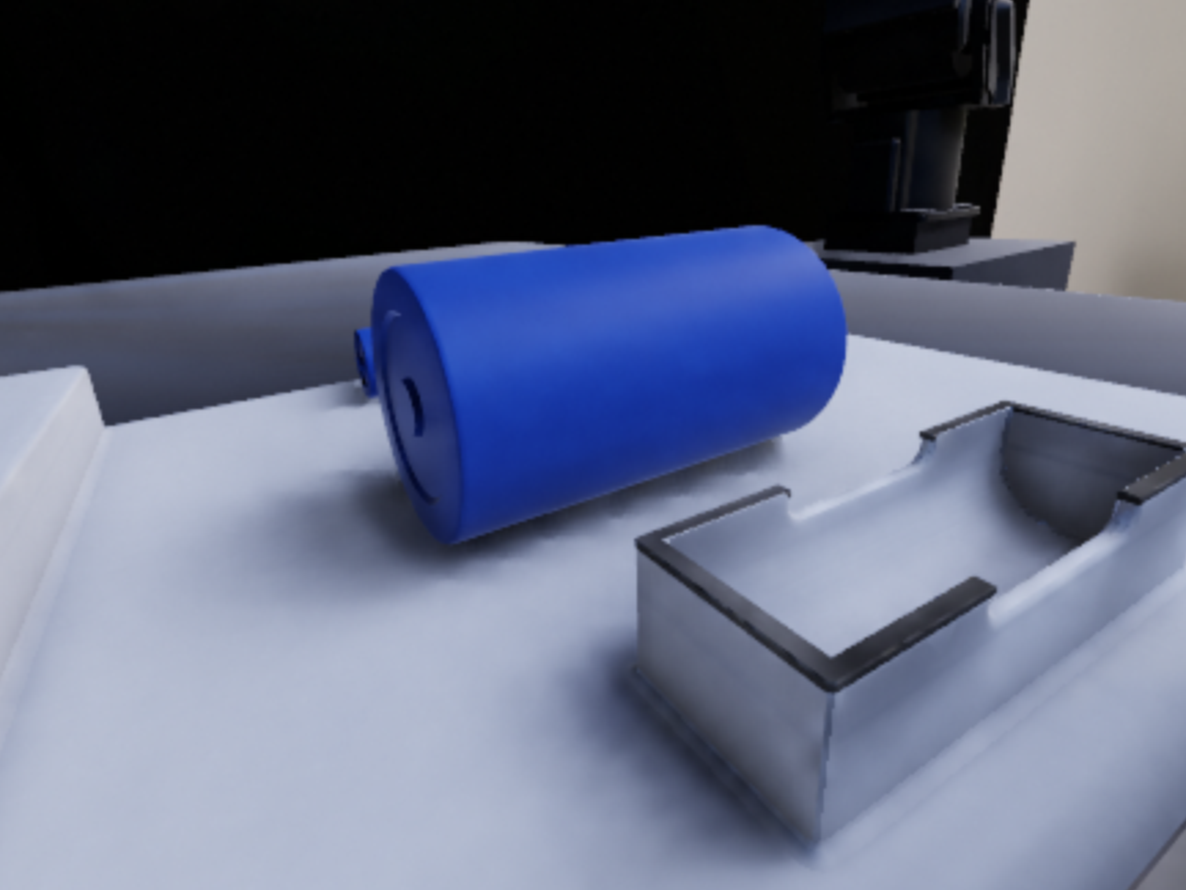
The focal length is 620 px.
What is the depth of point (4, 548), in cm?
6.2
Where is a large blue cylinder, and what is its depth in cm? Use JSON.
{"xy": [533, 377], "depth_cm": 6.2}
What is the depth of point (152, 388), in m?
0.173
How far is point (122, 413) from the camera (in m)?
0.153
